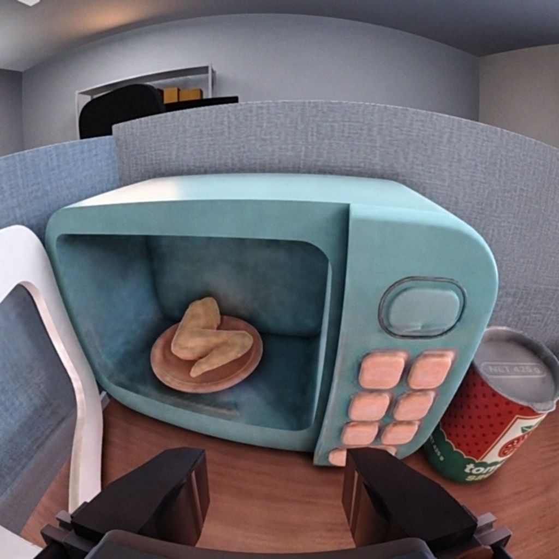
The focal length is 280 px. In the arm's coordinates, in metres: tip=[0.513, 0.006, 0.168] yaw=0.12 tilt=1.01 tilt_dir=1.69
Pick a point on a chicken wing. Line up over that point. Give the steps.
Chicken wing: pixel (222, 347)
Going straight down, the gripper lands at: (277, 530)
Gap right in the image: about -0.034 m
Gap up in the image: about 0.099 m
Image right, in the arm's axes = (cos(yaw), sin(yaw)) = (cos(0.12), sin(0.12)) = (0.993, 0.120)
Image up, in the arm's axes = (-sin(yaw), cos(yaw)) = (-0.120, 0.993)
Move = gap right * image right + gap up * image up = -0.034 * (0.993, 0.120) + 0.099 * (-0.120, 0.993) = (-0.046, 0.094) m
New position = tip + move = (0.513, 0.006) + (-0.046, 0.094) = (0.467, 0.100) m
Distance to move = sqrt((-0.046)^2 + 0.094^2) = 0.105 m
Lined up to begin with (within 0.02 m)? 0.105 >= 0.02, so no
